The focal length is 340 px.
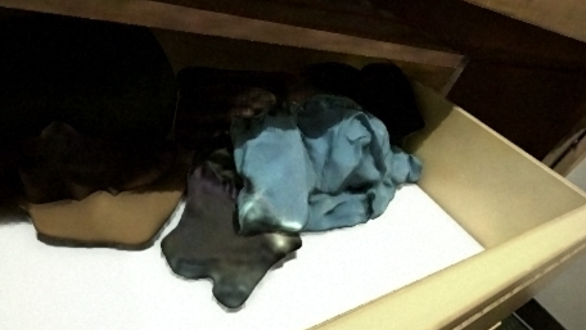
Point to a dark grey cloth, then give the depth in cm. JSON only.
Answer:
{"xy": [221, 249], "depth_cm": 32.8}

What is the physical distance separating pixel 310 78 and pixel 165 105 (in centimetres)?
26.5

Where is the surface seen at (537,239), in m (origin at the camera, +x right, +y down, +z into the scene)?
(0.144, 0.044, 0.206)

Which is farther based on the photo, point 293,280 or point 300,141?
point 300,141

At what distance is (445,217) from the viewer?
517mm

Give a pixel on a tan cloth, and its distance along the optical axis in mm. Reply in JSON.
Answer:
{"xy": [117, 225], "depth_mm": 298}

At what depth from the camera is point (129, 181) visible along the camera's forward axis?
333mm

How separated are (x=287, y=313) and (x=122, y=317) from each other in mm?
135

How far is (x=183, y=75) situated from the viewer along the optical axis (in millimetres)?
468

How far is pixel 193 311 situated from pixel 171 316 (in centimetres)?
1.7

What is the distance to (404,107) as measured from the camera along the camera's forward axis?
0.536 meters

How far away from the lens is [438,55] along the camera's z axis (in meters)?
0.474

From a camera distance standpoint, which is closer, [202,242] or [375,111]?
[202,242]

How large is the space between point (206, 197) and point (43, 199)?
138 mm

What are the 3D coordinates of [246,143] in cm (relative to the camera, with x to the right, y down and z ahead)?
(-4.8, -2.3, 34.7)

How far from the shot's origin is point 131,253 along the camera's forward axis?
0.307 meters

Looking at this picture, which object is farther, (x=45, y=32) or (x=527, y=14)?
(x=527, y=14)

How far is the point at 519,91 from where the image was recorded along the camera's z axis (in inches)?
43.96

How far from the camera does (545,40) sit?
104.7 centimetres

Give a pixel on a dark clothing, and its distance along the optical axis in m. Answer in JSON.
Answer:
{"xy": [25, 166], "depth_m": 0.276}
